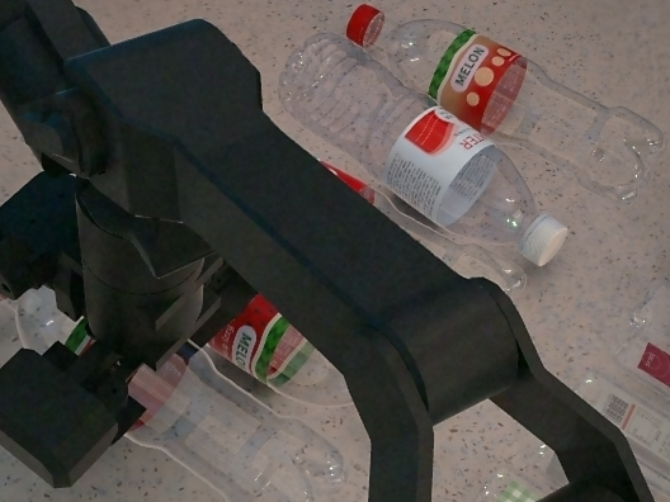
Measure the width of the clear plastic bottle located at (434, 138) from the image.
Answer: 2.5 in.
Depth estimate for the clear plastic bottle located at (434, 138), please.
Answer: 35.4 in.
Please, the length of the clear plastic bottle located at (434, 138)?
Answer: 8.0 in.
